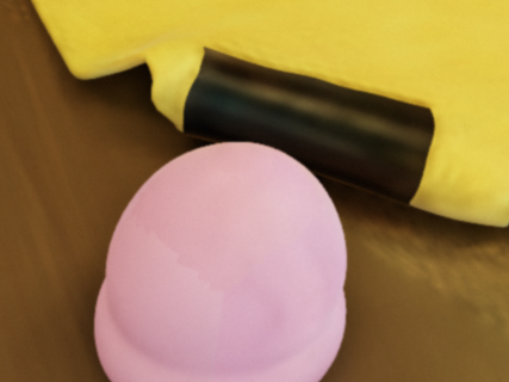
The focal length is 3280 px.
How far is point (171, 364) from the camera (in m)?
0.545
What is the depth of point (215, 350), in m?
0.540
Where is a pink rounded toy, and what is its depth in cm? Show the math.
Location: (204, 240)
Edges: (103, 281), (343, 286)
Size in pixels = sqrt((343 - 103)**2 + (286 - 281)**2) = 240 px
True size ~ 4.0 cm
Depth = focal length * true size / size in pixels = 3280 * 4.0 / 240 = 54.7 cm
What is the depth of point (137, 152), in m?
0.599
